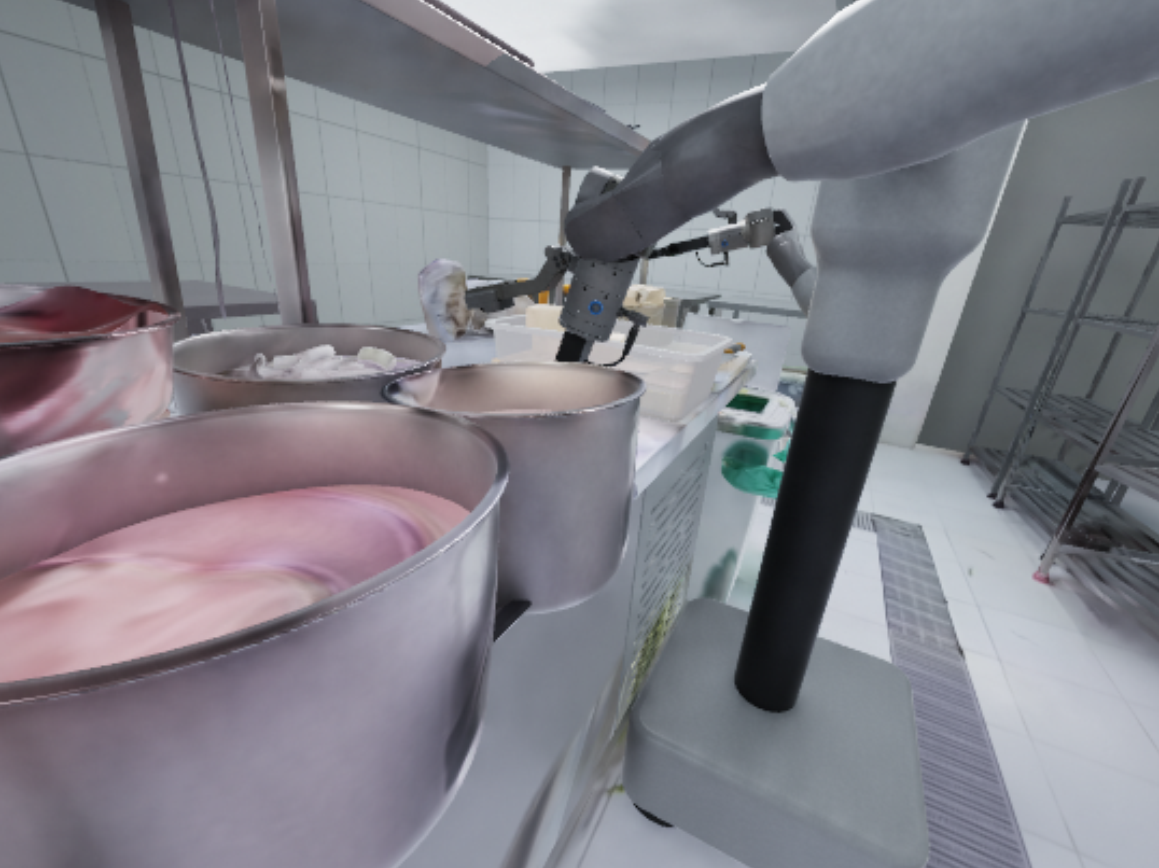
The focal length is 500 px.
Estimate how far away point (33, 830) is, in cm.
11.9
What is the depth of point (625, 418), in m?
0.31
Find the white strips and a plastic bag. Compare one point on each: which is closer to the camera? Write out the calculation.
White strips: at (304, 360), depth ≈ 43.5 cm
Plastic bag: at (453, 324), depth ≈ 121.1 cm
Comparison: 43.5 < 121.1
Answer: white strips
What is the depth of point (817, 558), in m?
0.85
